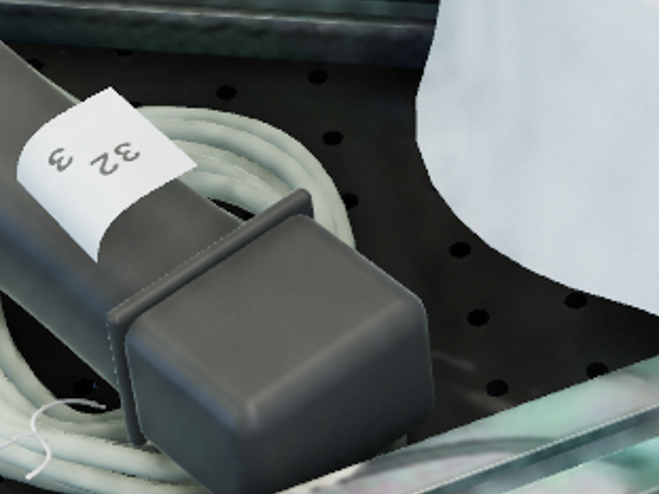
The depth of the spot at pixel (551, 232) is 87.5 cm.
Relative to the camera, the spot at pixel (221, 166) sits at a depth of 97.4 cm.
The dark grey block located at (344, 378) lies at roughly 86.0 cm from the camera.
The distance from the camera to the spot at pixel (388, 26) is 100.9 cm.
